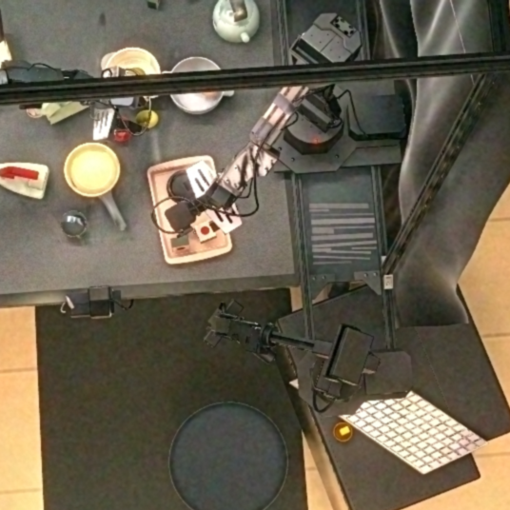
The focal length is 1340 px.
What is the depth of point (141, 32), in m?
2.895
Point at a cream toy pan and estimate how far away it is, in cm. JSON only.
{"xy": [89, 160], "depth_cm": 283.4}
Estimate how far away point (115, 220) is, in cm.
277.3
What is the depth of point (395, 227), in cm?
301.2
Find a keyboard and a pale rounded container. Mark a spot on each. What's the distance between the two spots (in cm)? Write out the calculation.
Keyboard: pixel (421, 449), depth ≈ 296.9 cm
Pale rounded container: pixel (246, 17), depth ≈ 281.9 cm
Difference in the image plane ≈ 100.4 cm
Depth difference = 296.9 − 281.9 = 15.0 cm
Straight-line distance = √(difference in the image plane² + depth difference²) = √(100.4² + 15.0²) = 101.5 cm
